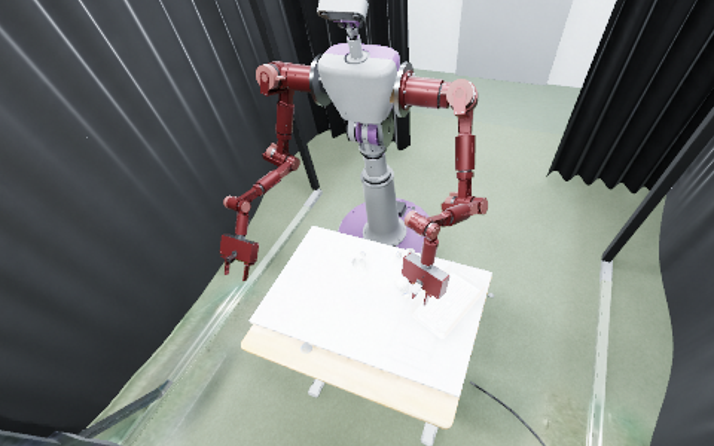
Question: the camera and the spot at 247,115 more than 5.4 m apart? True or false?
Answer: False.

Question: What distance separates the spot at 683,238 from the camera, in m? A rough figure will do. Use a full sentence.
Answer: From the viewpoint of this photo, the spot at 683,238 is 1.7 m away.

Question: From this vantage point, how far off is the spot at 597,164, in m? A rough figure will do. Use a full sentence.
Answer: The camera sees the spot at 597,164 at a depth of 2.2 m.

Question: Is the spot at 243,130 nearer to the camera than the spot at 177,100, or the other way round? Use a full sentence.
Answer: Between the spot at 243,130 and the spot at 177,100, the nearer to the camera turns out to be the spot at 177,100.

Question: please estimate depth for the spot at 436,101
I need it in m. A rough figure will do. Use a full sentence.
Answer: In camera coordinates, the spot at 436,101 has a depth of 1.2 m.

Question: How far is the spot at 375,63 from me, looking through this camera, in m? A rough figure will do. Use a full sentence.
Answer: The spot at 375,63 sits 1.2 m from the camera.

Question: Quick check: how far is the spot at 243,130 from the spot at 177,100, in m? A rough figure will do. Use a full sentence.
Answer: The distance of the spot at 243,130 from the spot at 177,100 is about 0.6 m.

